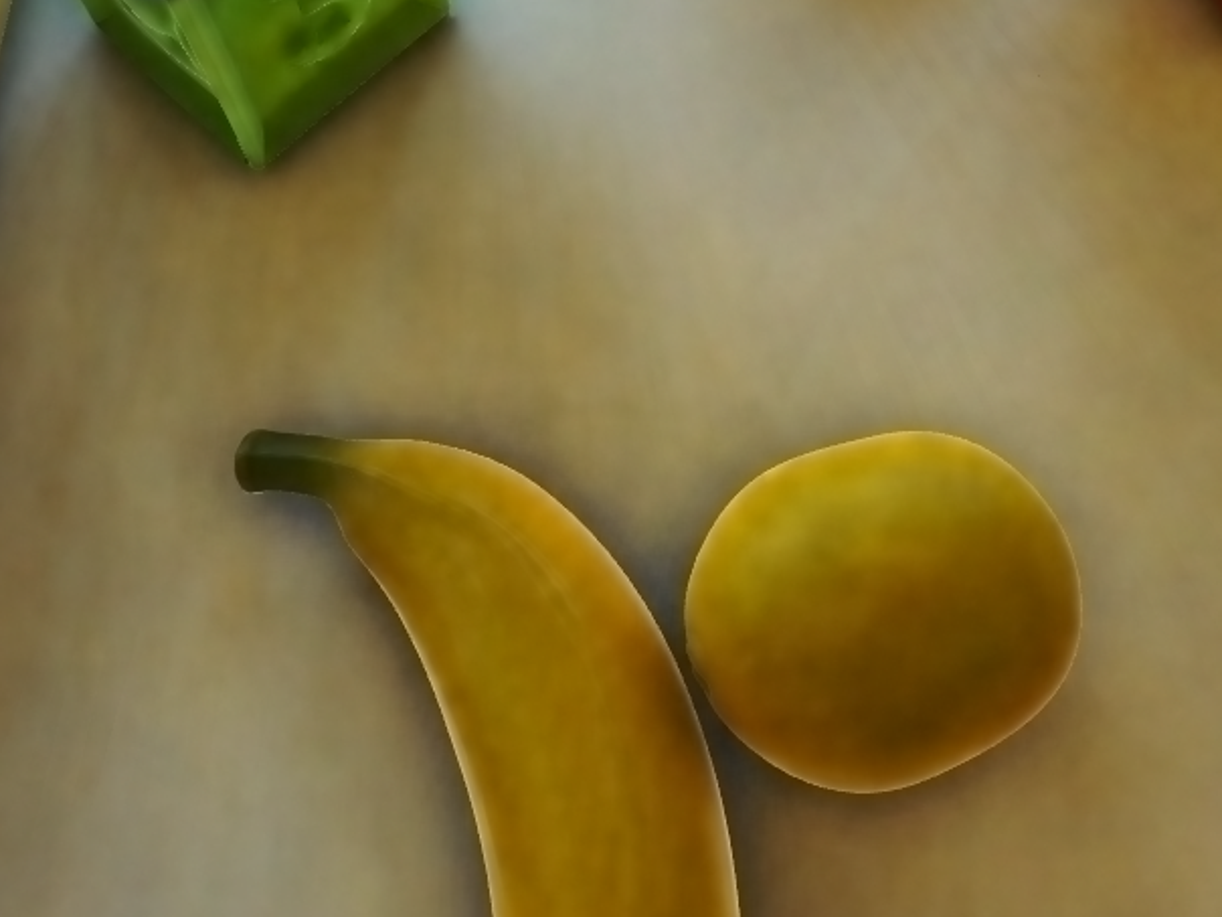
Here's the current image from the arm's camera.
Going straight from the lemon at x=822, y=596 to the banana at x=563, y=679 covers 1.6 inches.
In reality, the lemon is 2.3 inches wide.
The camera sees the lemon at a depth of 6.5 inches.
